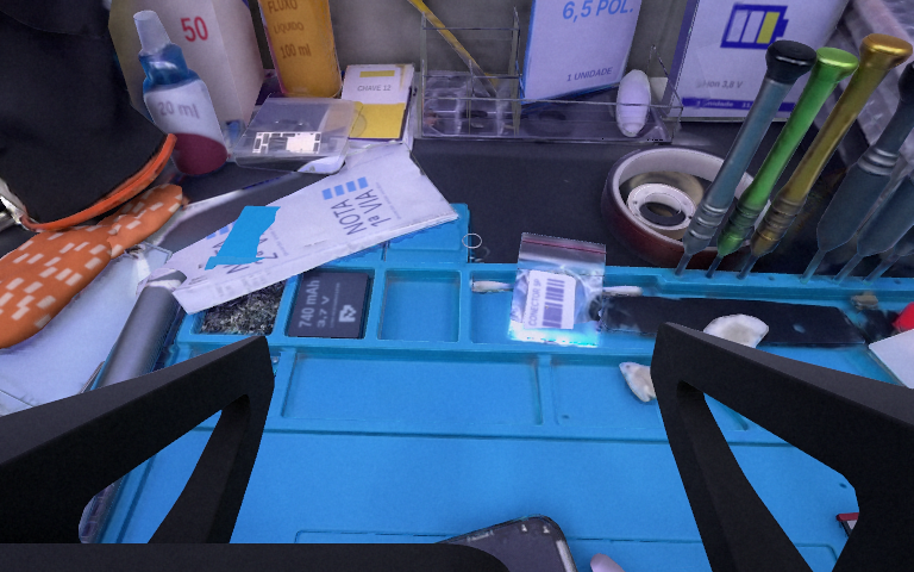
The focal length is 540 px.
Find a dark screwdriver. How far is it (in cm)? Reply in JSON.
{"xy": [856, 199], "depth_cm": 21.8}
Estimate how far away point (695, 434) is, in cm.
10.7
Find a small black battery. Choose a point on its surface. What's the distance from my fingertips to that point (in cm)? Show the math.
Where the fingertips would meet: at (461, 352), depth ~ 12.6 cm
Small black battery: at (330, 294), depth ~ 25.4 cm
Forward = object depth - fingertip depth = 25.4 - 12.6 = 12.8 cm
Right of the fingertips ~ -6.1 cm
Down from the fingertips ~ -1.1 cm
Distance = sqrt(forward**2 + right**2 + down**2) = sqrt(12.8**2 + (-6.1)**2 + (-1.1)**2) = 14.2 cm
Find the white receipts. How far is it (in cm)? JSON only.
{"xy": [335, 210], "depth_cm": 29.3}
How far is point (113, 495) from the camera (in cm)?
19.9
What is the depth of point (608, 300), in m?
0.260
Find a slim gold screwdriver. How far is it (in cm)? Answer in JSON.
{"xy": [881, 51], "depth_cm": 17.7}
